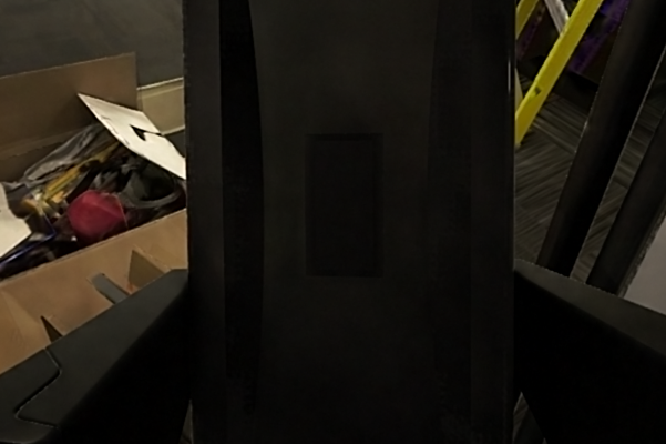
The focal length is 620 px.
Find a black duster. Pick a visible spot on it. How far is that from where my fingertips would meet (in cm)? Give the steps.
Where the fingertips would meet: pixel (336, 294), depth ≈ 10.8 cm
Black duster: pixel (357, 433), depth ≈ 9.2 cm
Ahead = object depth - fingertip depth = 9.2 - 10.8 = -1.6 cm
Right of the fingertips ≈ 0.3 cm
Down from the fingertips ≈ 1.7 cm
Total distance = sqrt(ahead^2 + right^2 + down^2) = sqrt((-1.6)^2 + 0.3^2 + 1.7^2) = 2.4 cm
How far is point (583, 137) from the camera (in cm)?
37.2
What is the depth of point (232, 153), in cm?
9.1
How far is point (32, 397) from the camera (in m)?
0.060
